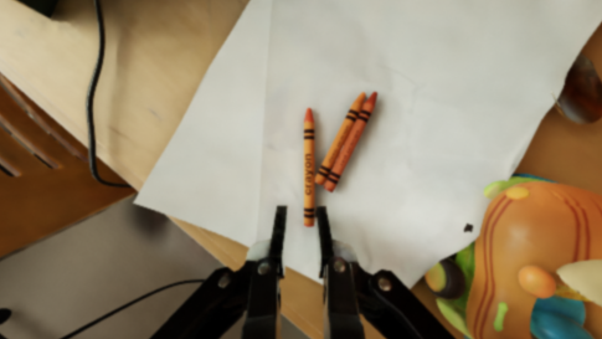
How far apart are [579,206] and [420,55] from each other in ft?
0.405

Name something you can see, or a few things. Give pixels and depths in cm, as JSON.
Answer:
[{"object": "red orange crayon", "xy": [348, 149], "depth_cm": 14.2}, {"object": "black lamp cord", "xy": [91, 93], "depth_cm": 14.1}]

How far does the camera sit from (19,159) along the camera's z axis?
254 millimetres

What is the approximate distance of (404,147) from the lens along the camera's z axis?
0.147 metres

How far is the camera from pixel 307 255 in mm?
154

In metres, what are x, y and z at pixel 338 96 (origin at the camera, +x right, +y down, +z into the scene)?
(0.028, -0.056, 0.148)

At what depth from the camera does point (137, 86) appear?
0.499ft

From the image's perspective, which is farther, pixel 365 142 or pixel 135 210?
pixel 135 210

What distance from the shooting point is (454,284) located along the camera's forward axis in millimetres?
129

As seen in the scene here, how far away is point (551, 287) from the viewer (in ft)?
0.311

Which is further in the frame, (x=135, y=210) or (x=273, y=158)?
(x=135, y=210)

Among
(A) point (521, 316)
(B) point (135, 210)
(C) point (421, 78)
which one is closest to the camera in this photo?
(A) point (521, 316)

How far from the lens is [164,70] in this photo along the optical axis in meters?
0.151

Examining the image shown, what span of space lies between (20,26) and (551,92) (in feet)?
1.301

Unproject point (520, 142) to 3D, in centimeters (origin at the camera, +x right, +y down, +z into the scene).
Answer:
(14.5, -1.8, 13.0)

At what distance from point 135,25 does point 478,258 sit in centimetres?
29.9

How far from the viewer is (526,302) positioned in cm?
10.7

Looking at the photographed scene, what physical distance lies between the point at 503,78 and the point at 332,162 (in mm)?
130
